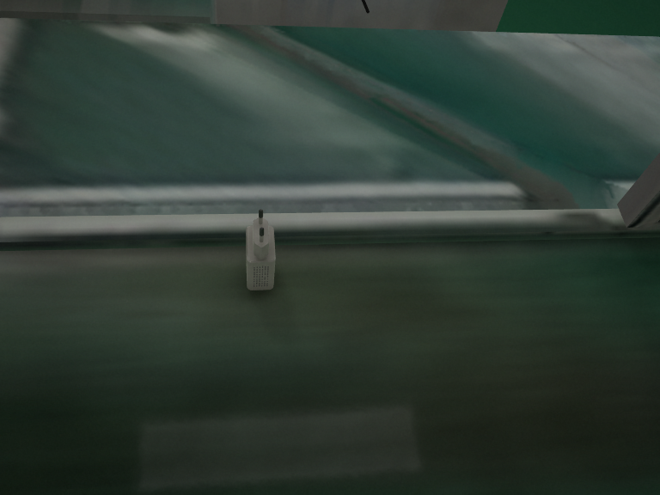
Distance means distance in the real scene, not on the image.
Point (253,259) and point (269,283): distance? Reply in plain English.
About 4.1 centimeters, straight-line.
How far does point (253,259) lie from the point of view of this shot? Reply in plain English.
It's 55.0 centimeters away.
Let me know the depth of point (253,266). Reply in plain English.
Roughly 55.6 centimeters.
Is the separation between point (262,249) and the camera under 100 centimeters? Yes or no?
yes
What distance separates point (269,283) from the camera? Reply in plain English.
Roughly 58.3 centimeters from the viewpoint.
